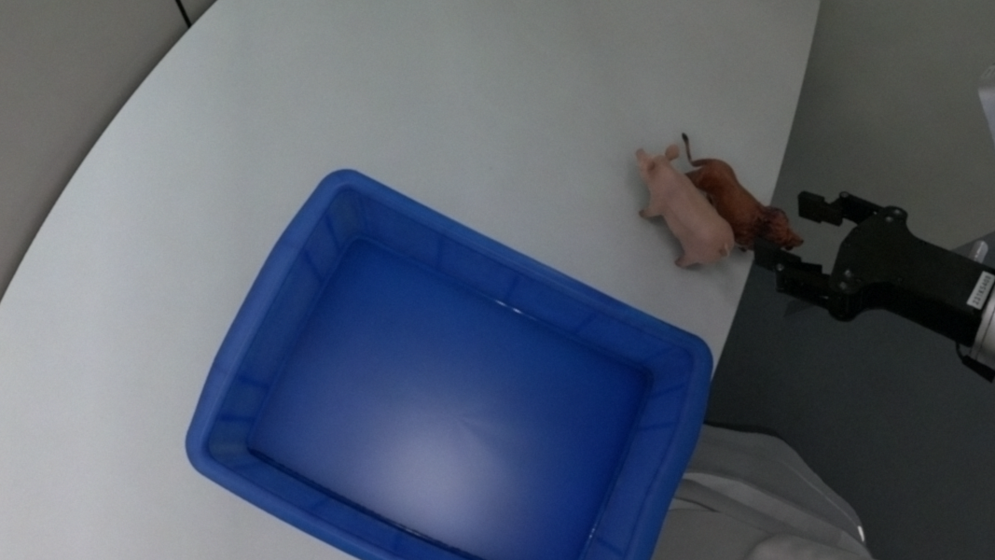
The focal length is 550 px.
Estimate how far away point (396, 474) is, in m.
0.311
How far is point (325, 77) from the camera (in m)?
0.371
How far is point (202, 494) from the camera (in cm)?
28.0
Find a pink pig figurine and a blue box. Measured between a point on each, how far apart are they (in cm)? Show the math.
Pink pig figurine: at (679, 193), depth ≈ 35.4 cm
Blue box: at (401, 367), depth ≈ 32.8 cm
Offset across the image ≈ 20.9 cm
Depth offset = 35.4 − 32.8 = 2.6 cm
Straight-line distance = √(offset across the image² + depth offset²) = √(20.9² + 2.6²) = 21.1 cm
